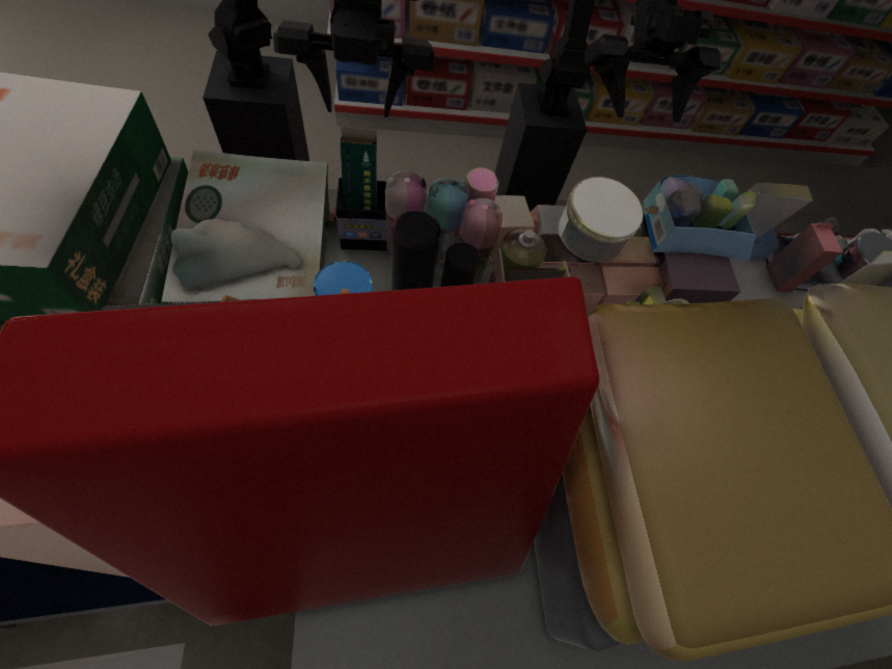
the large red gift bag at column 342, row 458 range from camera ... 38 cm
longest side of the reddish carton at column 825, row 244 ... 14 cm
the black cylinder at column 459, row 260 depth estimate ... 67 cm
